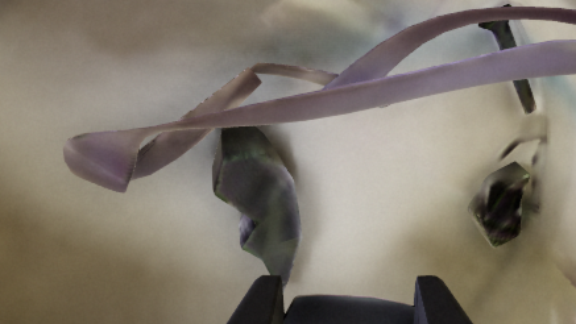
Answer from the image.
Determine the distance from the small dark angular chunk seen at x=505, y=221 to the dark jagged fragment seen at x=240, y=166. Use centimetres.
5.7 cm.
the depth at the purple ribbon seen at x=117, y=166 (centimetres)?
9.3 cm.
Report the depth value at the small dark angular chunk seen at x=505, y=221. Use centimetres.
14.1 cm.
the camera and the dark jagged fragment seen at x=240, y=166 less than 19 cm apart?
Yep.
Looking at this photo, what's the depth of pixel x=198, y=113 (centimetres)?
10.4 cm.
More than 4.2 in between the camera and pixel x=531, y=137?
Yep.
